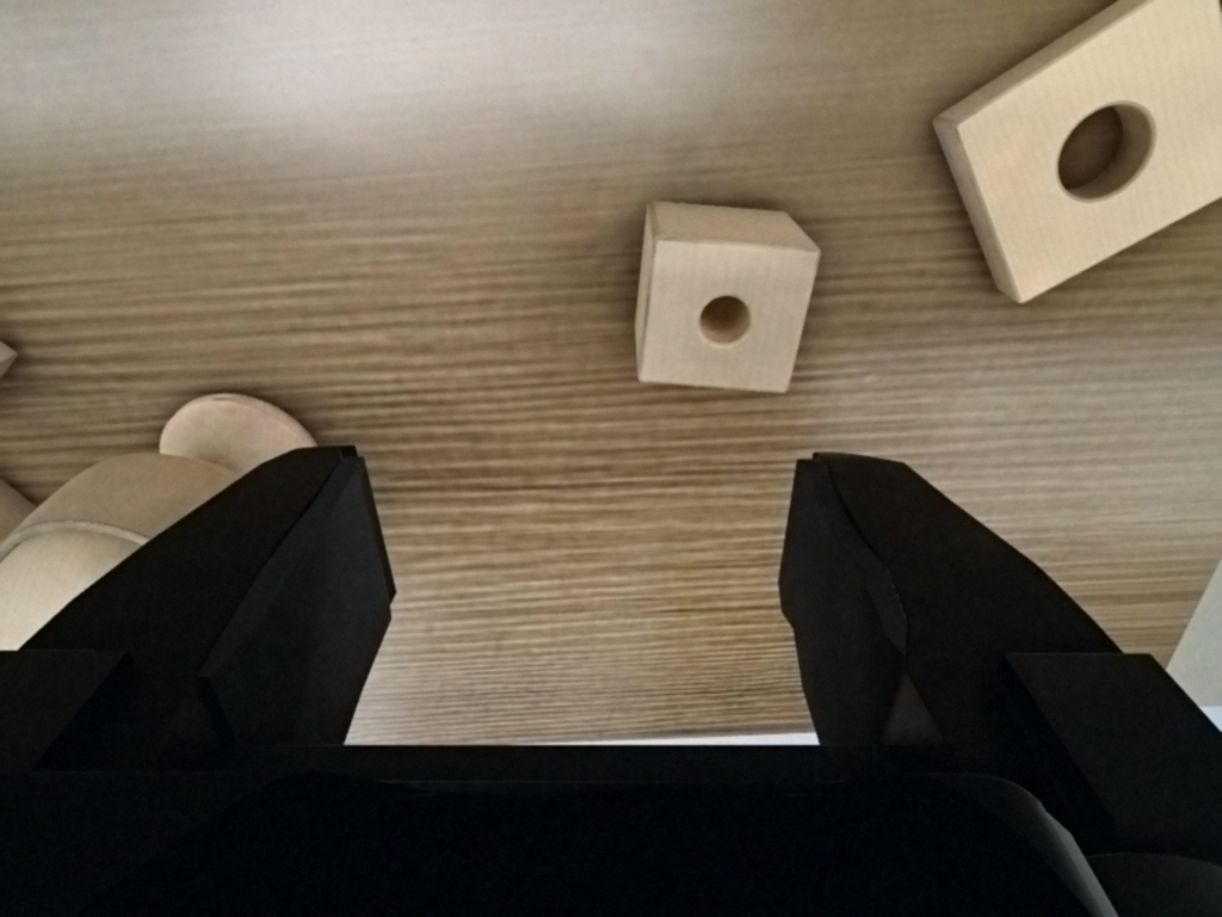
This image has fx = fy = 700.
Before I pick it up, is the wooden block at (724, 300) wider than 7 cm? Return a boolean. false
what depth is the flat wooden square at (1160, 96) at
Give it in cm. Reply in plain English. Along the camera's viewing axis, the flat wooden square at (1160, 96) is 13.1 cm out.
